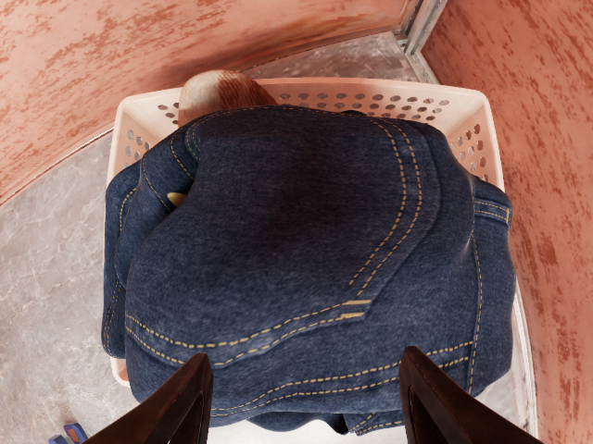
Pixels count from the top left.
Question: Range to the pink plastic basket at pixel <477, 106>? No need to be exact. Reply in plain English.
Answer: Roughly 9 in.

Question: Pixel <492, 346> from the pink plastic basket at pixel <477, 106>, distance? No need to be exact. Reply in plain English.
Answer: It comes to 8 in.

Question: Distance of pixel <500, 214> from camera < 10 in? True or false?
Answer: True

Question: How far is pixel <507, 130> to pixel <501, 371>? No need to be exact. Reply in plain English.
Answer: Roughly 10 in in a straight line.

